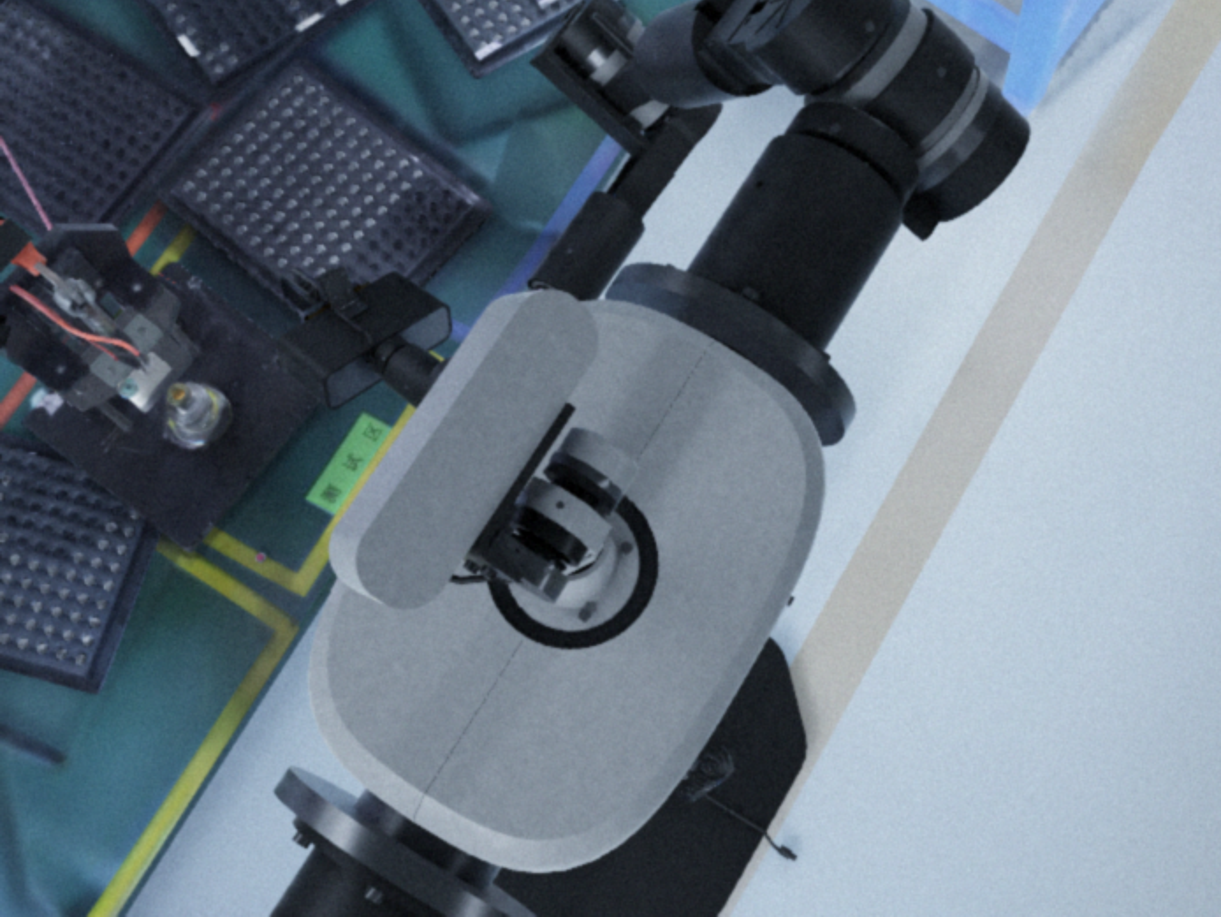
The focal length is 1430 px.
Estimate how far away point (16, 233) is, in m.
1.122
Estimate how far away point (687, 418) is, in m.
0.785
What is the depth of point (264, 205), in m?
1.499
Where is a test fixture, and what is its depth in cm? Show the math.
Pixel: (196, 377)
Edge pixels: (66, 457), (203, 283)
Size in pixels = √((203 − 66)² + (457 − 283)²) = 221 px
True size ≈ 21.8 cm
Distance = focal length × true size ÷ size in pixels = 1430 × 21.8 ÷ 221 = 141.1 cm
